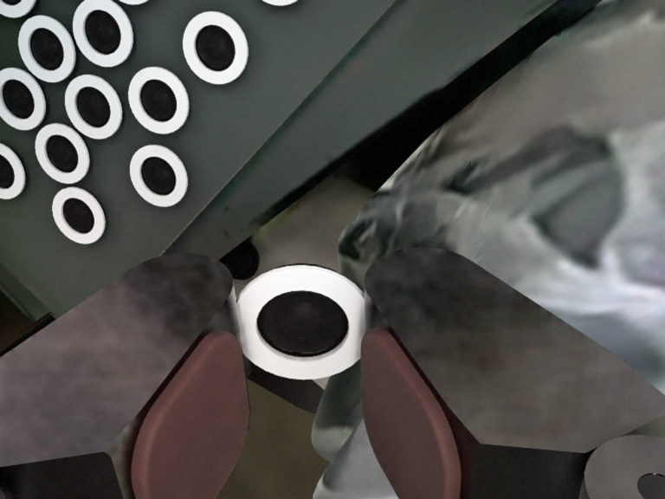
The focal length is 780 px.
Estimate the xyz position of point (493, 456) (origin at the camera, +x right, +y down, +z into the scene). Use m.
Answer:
(0.022, 0.028, 0.104)

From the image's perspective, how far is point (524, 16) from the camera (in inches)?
10.69

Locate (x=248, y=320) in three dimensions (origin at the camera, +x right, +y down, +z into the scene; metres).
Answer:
(-0.016, 0.013, 0.144)

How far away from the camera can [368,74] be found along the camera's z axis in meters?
0.299

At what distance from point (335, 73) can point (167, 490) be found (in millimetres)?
215

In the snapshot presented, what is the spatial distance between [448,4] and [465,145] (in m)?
0.051

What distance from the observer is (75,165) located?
1.105 feet

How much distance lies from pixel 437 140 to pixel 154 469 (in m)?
0.210

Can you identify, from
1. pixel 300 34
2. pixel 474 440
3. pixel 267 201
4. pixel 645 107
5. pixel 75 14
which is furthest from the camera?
pixel 267 201

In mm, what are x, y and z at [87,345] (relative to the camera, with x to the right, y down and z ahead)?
(-38, 15, 122)

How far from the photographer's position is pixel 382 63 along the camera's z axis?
29.5 centimetres

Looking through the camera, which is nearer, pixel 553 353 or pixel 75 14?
pixel 553 353

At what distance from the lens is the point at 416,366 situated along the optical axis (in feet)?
0.381

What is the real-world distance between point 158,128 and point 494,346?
227 mm

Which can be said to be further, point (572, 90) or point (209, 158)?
point (209, 158)

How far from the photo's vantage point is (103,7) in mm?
300

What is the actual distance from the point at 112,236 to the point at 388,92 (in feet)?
0.470

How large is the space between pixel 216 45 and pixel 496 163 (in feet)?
0.372

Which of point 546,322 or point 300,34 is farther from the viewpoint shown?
point 300,34

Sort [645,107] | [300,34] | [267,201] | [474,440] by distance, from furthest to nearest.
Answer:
[267,201], [300,34], [645,107], [474,440]

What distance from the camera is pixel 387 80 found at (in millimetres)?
297

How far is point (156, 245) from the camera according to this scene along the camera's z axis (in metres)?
0.346

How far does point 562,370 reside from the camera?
11.4 cm
